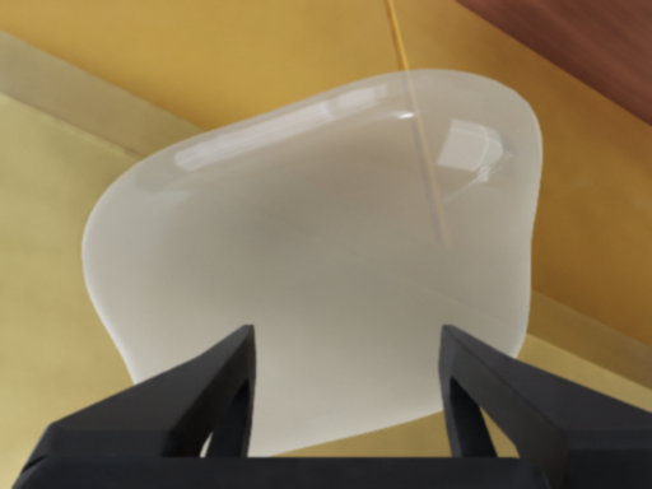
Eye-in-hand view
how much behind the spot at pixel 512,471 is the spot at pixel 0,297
9.6 cm

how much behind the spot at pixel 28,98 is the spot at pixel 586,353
5.8 cm

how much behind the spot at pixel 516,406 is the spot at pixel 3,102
3.4 cm

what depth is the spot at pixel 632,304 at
29.7 cm

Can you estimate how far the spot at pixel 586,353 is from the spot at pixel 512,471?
13.3 cm

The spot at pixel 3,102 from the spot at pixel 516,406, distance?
12.3 cm

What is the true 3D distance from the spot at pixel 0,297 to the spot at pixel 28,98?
6.4 cm

